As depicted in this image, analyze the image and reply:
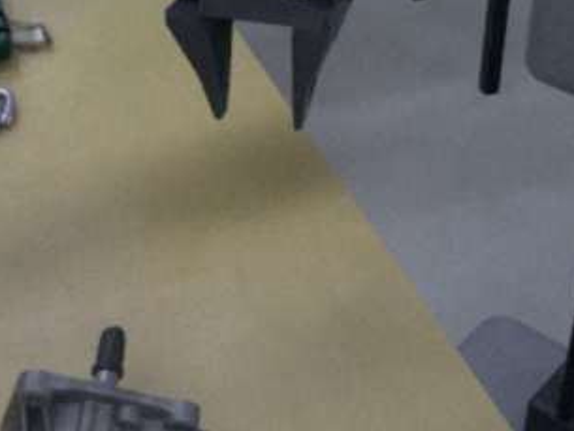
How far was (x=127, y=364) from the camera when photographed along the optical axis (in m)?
0.69

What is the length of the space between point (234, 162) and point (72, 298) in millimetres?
175

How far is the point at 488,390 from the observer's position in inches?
52.88

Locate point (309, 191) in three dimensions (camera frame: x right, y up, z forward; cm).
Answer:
(1.7, 1.8, 81.7)

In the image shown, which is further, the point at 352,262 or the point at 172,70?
the point at 172,70

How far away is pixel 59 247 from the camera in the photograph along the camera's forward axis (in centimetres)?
77.6

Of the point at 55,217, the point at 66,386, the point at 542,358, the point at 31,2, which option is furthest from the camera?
the point at 542,358

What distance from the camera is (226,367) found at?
0.69 m

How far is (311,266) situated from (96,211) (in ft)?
0.54

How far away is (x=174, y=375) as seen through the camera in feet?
2.25

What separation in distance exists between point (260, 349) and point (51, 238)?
0.18 meters

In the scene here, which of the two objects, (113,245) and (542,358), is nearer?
(113,245)

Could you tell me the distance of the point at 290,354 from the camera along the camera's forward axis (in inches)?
27.37

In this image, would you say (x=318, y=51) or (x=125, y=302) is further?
(x=125, y=302)

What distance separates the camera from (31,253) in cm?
77.2

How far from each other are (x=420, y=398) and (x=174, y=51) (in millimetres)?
430

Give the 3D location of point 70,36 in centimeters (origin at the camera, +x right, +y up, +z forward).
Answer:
(-19.2, 15.9, 98.8)

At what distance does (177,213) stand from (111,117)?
0.443ft

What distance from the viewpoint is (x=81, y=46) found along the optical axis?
97.5cm

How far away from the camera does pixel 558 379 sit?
1.24m

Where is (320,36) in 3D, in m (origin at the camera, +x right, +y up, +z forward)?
(0.018, 0.093, 0.572)

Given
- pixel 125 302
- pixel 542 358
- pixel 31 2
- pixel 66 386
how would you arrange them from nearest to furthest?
1. pixel 66 386
2. pixel 125 302
3. pixel 31 2
4. pixel 542 358

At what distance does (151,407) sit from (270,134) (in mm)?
349
